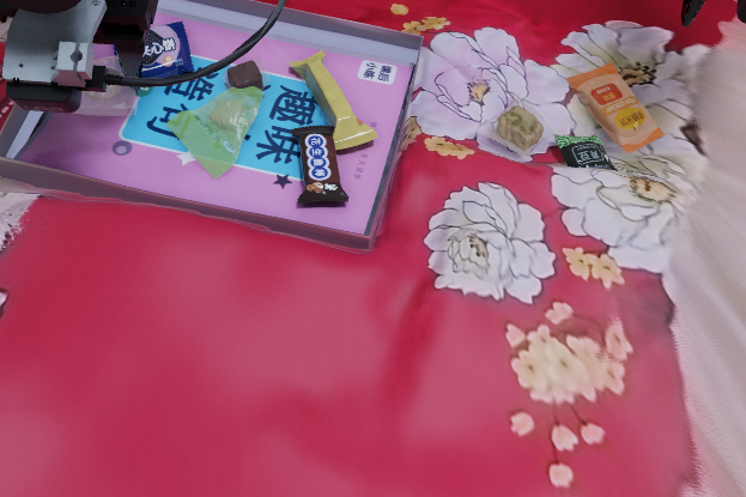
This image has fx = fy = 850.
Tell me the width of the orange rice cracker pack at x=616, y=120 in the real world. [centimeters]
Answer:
4.5 cm
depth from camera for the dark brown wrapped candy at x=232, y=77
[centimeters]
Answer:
75.7 cm
